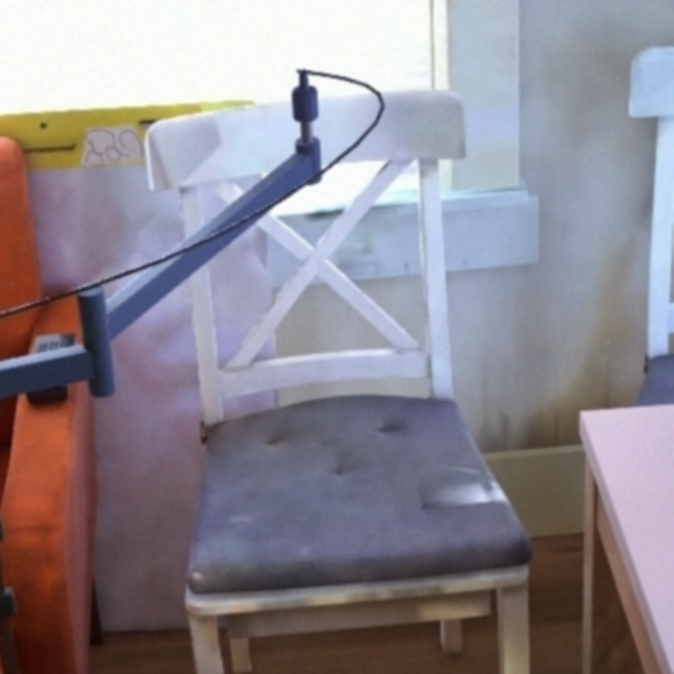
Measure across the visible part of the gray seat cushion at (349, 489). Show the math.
Real size ≈ 39.7 cm
Endpoints: (197, 503), (493, 476)
Apparent size = sqrt((493 - 197)^2 + (503 - 476)^2) = 297 px
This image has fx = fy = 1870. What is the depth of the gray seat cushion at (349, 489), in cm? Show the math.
Distance = focal length * real size / apparent size = 1870 * 39.7 / 297 = 250.0 cm
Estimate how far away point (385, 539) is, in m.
2.392
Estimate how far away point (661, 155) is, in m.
2.630
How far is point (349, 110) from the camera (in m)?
2.559
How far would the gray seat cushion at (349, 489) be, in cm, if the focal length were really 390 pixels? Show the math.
Distance = focal length * real size / apparent size = 390 * 39.7 / 297 = 52.1 cm
